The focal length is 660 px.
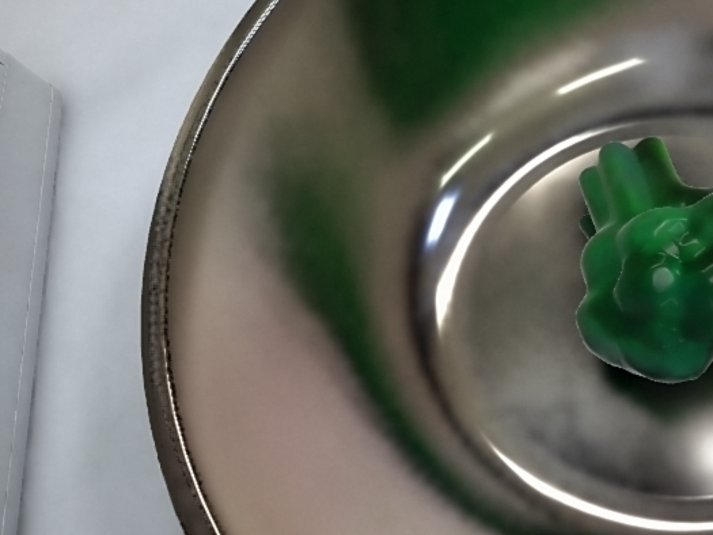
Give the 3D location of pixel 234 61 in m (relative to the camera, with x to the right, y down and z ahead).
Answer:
(-0.027, -0.046, 0.145)

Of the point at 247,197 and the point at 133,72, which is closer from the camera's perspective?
the point at 247,197

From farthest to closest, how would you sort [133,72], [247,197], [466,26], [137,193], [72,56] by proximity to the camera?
[72,56]
[133,72]
[137,193]
[466,26]
[247,197]

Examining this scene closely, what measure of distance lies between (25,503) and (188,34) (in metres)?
0.19

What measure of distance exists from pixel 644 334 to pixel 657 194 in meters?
0.04

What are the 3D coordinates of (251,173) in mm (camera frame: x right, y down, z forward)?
(-24, -22, 153)

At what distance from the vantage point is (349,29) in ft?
0.53

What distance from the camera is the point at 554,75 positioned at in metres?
0.18

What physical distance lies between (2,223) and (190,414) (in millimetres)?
176

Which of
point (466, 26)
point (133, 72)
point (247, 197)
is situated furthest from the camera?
point (133, 72)

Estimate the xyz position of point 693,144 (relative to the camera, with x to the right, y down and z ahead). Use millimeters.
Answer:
(87, -32, 167)

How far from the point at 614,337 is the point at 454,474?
0.05 metres

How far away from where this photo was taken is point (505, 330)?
0.559ft

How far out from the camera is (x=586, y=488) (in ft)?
0.48

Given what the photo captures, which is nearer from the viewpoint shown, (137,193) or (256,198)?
(256,198)

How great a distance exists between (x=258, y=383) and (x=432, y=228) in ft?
0.24

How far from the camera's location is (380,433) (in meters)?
0.15

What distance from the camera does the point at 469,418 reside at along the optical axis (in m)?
0.16

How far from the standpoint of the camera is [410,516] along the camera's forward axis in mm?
139

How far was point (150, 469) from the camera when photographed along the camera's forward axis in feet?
0.67

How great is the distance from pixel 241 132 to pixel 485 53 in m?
0.07

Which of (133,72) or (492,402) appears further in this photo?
(133,72)

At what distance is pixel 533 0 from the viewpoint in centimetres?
16.9
